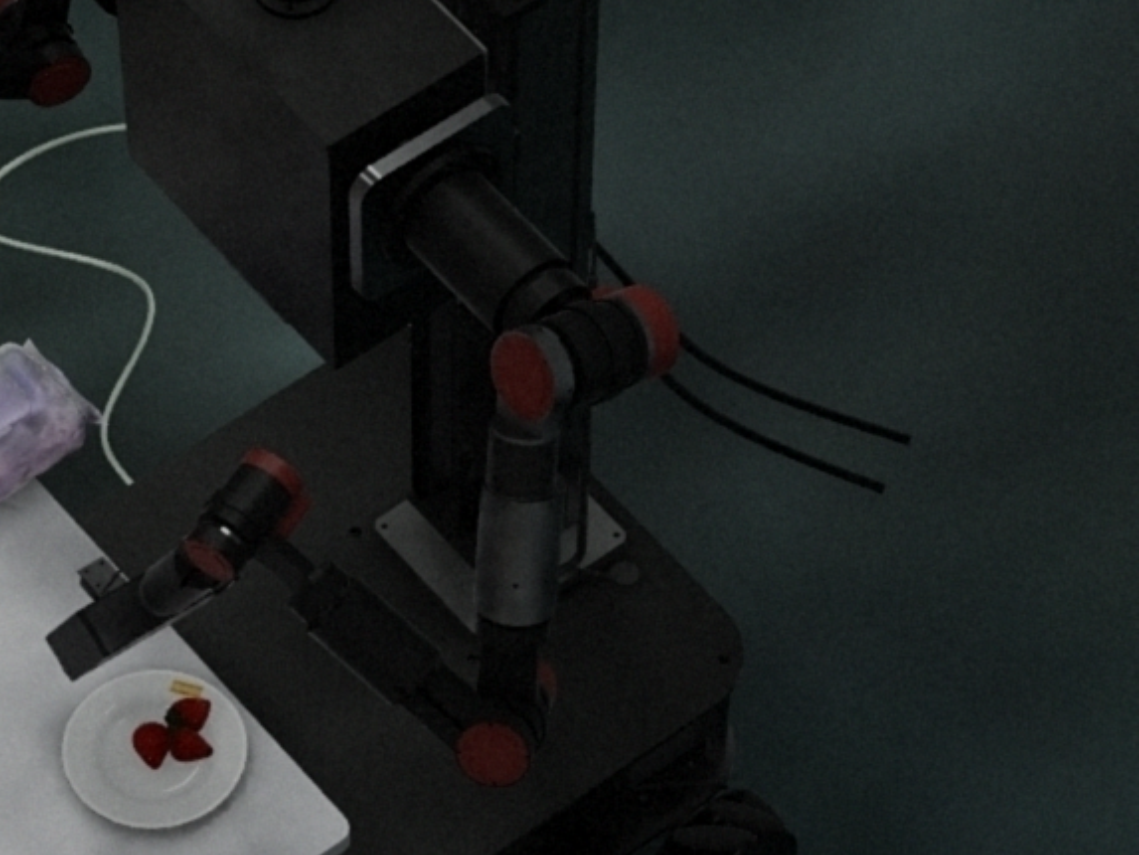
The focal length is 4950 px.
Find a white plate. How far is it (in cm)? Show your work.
Position in the image: (92, 762)
Opposite edges: (61, 749), (247, 749)
Size in the image = 247 - 61 = 186 px
True size ≈ 15.7 cm
Depth = focal length * true size / size in the image = 4950 * 15.7 / 186 = 417.8 cm
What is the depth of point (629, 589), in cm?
481.1
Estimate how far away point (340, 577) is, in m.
3.908
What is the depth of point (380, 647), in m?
3.904
